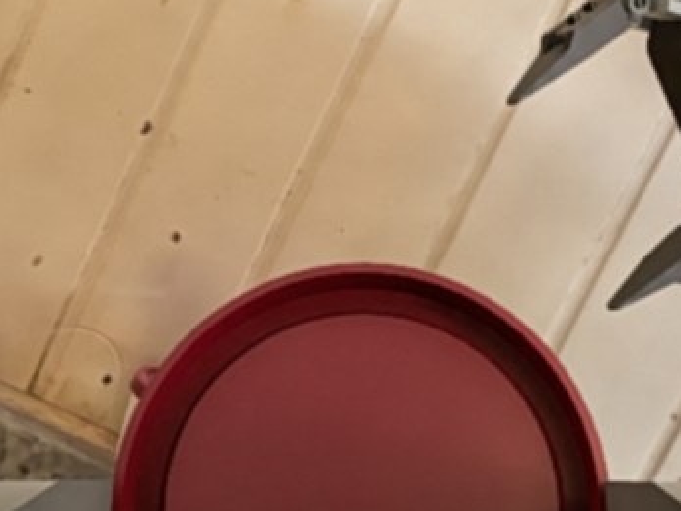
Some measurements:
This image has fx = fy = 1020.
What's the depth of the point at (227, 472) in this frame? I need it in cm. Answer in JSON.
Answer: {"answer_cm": 17.2}
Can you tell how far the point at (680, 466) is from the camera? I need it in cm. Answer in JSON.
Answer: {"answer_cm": 71.7}
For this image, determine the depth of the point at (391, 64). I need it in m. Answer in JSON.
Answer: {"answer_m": 0.693}
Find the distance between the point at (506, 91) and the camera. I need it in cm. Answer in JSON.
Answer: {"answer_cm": 69.3}
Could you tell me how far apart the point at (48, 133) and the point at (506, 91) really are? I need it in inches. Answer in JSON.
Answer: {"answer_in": 12.3}
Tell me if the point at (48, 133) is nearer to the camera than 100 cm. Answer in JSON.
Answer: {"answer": true}
